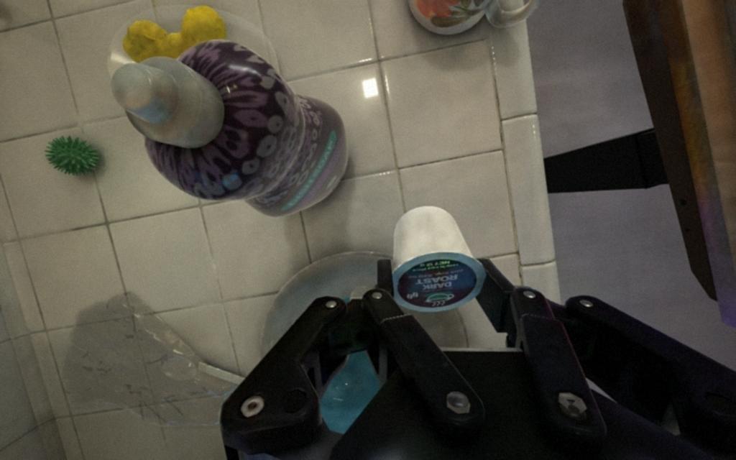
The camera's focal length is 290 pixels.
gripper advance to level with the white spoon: 4.3 in
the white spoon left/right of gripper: Left
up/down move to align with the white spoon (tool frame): 7.5 in down
